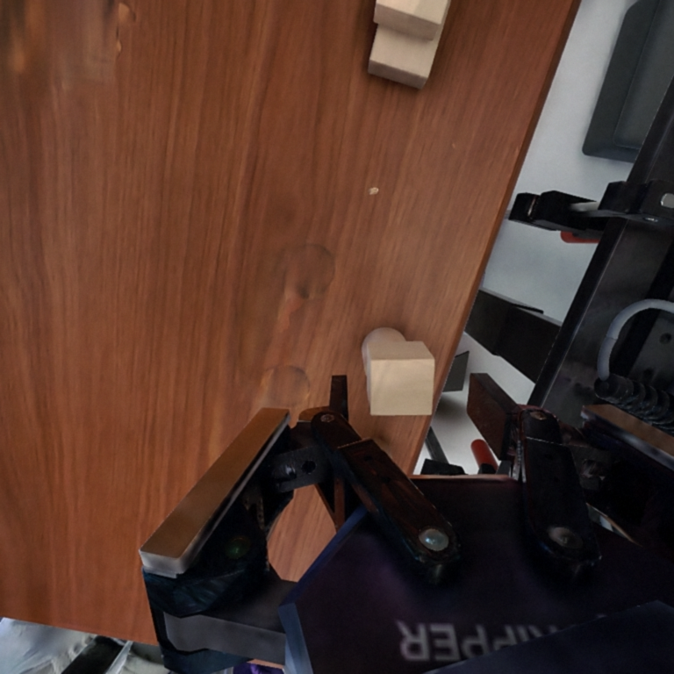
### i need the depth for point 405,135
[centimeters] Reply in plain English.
From where the picture was taken, point 405,135 is about 18.6 centimetres away.

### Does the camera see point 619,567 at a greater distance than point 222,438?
no

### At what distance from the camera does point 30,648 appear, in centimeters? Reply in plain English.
Looking through the camera, point 30,648 is about 51.0 centimetres away.

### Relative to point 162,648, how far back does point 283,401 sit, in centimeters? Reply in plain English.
Along the depth axis, point 283,401 lies beyond point 162,648 by 16.4 centimetres.

